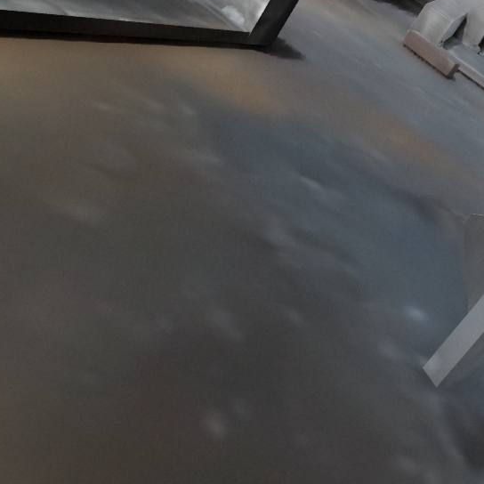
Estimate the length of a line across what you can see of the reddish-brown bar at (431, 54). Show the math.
Physical size ≈ 2.7 cm
Edge pixels: (406, 35), (455, 71)
Apparent size = √((455 − 406)² + (71 − 35)²) = 61 px
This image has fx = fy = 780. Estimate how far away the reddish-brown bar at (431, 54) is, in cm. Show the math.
Depth = focal length × physical size / apparent size = 780 × 2.7 / 61 = 34.5 cm
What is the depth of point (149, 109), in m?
0.132
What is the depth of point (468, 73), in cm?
38.0
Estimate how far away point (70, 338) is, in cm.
7.6
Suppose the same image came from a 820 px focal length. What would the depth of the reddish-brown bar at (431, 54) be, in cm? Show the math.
Depth = focal length × physical size / apparent size = 820 × 2.7 / 61 = 36.3 cm
